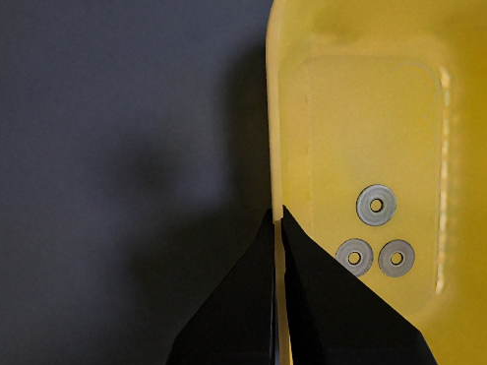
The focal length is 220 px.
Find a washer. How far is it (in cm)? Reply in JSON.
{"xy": [407, 260], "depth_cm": 17.3}
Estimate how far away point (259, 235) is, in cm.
8.3
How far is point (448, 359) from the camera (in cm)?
15.3
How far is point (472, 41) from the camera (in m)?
0.14
